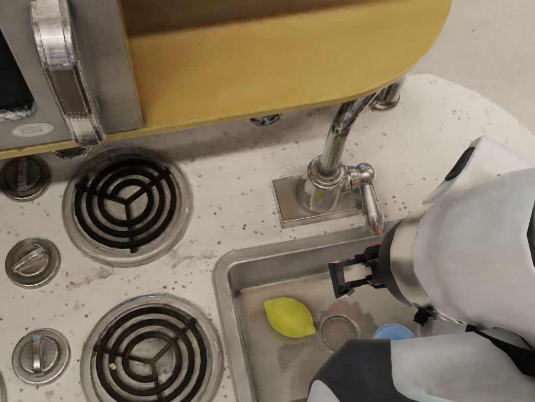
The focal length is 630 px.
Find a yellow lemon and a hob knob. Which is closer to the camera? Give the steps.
Yellow lemon: pixel (286, 317), depth ~ 65.9 cm
Hob knob: pixel (37, 354), depth ~ 57.9 cm
Compare the depths: 57.9 < 65.9
Closer: hob knob
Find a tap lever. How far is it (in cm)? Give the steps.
Location: (368, 172)
Edges: (359, 163), (376, 235)
Apparent size = sqrt((376 - 359)**2 + (235 - 163)**2) = 74 px
True size ~ 7.6 cm
Depth = focal length * true size / apparent size = 630 * 7.6 / 74 = 64.7 cm
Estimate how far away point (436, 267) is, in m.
0.366
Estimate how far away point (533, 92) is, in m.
1.453
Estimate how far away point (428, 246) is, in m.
0.380
